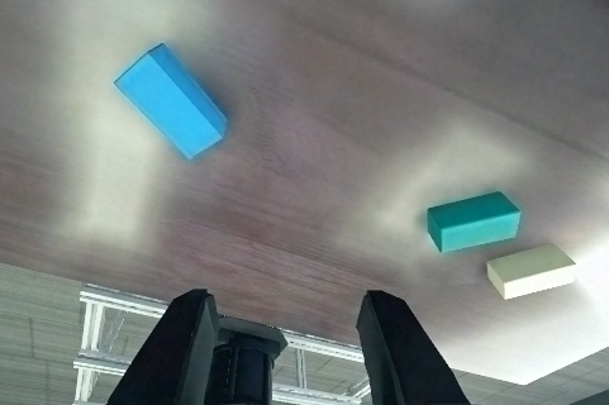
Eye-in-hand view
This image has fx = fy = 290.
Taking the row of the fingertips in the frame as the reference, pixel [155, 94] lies above it.
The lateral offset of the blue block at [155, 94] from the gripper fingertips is 0.074m to the left.
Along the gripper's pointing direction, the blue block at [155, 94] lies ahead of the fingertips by 0.106m.
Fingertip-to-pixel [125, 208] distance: 0.201m.
